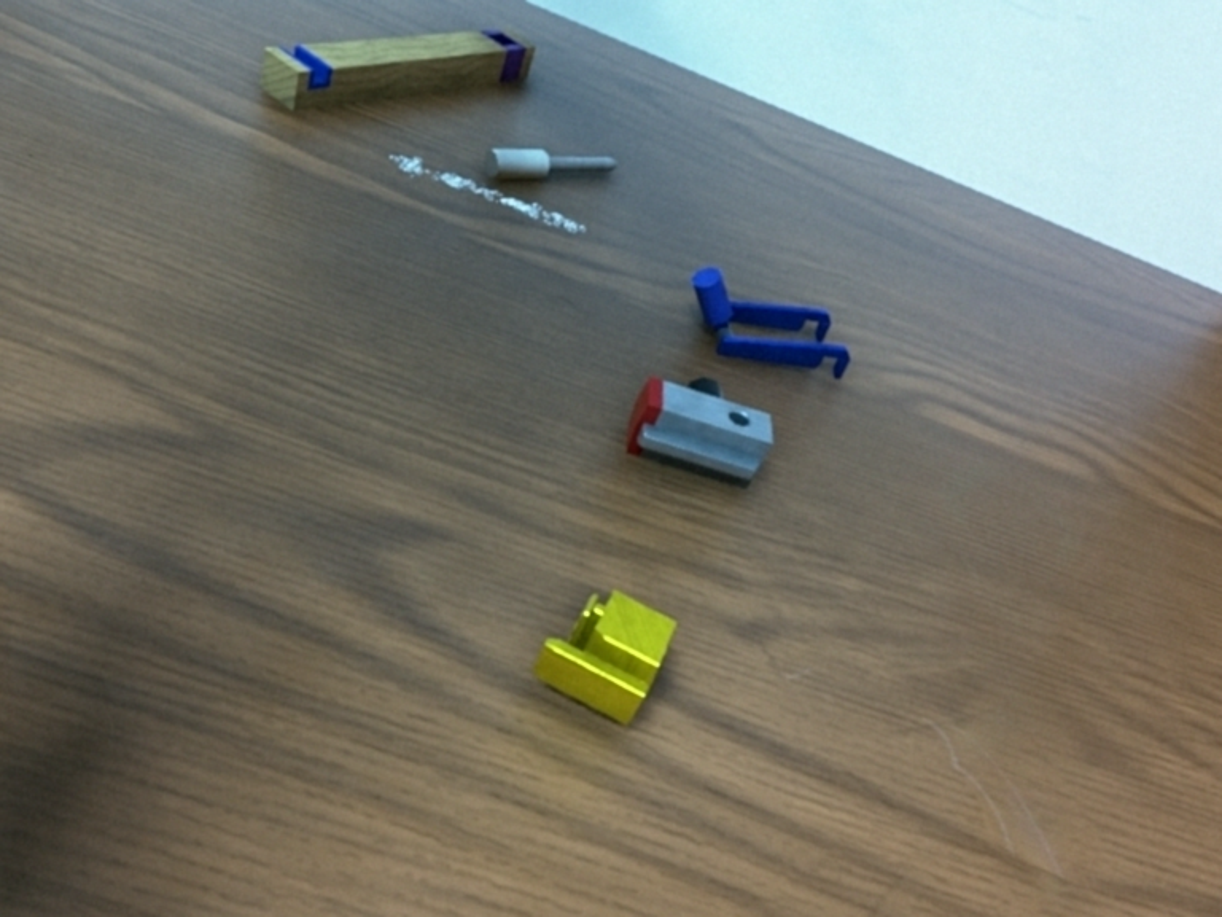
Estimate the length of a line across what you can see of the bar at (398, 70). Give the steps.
Actual size ~ 3.2 cm
Opposite edges: (396, 38), (400, 95)
Size in pixels = sqrt((400 - 396)**2 + (95 - 38)**2) = 57 px
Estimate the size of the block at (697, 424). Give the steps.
Actual size ~ 5.1 cm
Opposite edges: (635, 405), (769, 447)
Size in pixels = sqrt((769 - 635)**2 + (447 - 405)**2) = 140 px
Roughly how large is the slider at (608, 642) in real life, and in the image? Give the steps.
Actual size ~ 3.1 cm
Opposite edges: (579, 700), (631, 599)
Size in pixels = sqrt((631 - 579)**2 + (700 - 599)**2) = 114 px
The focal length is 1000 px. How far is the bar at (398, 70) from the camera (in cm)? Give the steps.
Distance from the camera = focal length * actual size / size in pixels = 1000 * 3.2 / 57 = 56.1 cm
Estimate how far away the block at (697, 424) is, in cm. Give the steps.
Distance from the camera = focal length * actual size / size in pixels = 1000 * 5.1 / 140 = 36.4 cm
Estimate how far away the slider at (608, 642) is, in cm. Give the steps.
Distance from the camera = focal length * actual size / size in pixels = 1000 * 3.1 / 114 = 27.2 cm
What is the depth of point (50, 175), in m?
0.380
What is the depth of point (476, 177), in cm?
49.6
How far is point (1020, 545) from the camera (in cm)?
41.4
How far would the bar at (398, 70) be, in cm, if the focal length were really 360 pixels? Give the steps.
Distance from the camera = focal length * actual size / size in pixels = 360 * 3.2 / 57 = 20.2 cm
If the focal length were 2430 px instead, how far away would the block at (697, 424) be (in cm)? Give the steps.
Distance from the camera = focal length * actual size / size in pixels = 2430 * 5.1 / 140 = 88.5 cm
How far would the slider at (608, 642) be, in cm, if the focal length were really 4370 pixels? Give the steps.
Distance from the camera = focal length * actual size / size in pixels = 4370 * 3.1 / 114 = 118.8 cm
